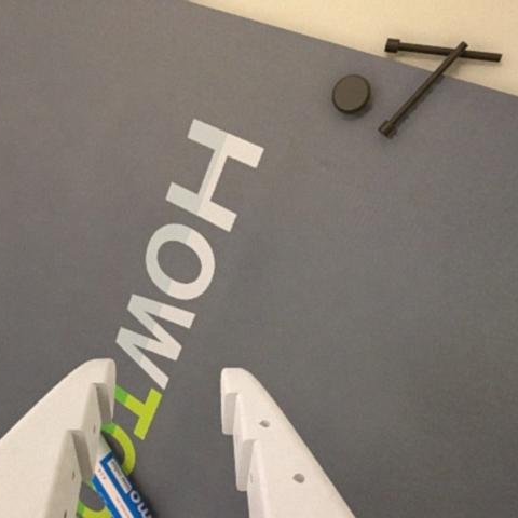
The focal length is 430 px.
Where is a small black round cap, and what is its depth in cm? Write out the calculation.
Location: (346, 94)
Endpoints: (343, 77), (360, 112)
Size in the image = √((360 − 343)² + (112 − 77)²) = 39 px
Real size ≈ 1.6 cm
Depth = focal length × real size / size in the image = 430 × 1.6 / 39 = 17.6 cm
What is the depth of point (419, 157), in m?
0.174
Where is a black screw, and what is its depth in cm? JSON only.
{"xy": [401, 112], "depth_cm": 17.1}
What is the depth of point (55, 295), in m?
0.272
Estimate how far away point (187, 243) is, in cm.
22.6
